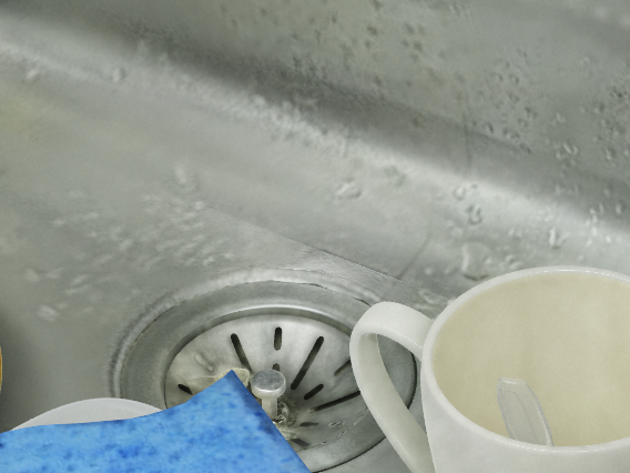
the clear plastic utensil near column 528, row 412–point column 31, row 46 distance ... 44 centimeters
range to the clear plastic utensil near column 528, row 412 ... 73 centimeters
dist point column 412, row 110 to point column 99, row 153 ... 14 centimeters
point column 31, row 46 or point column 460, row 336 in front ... point column 460, row 336
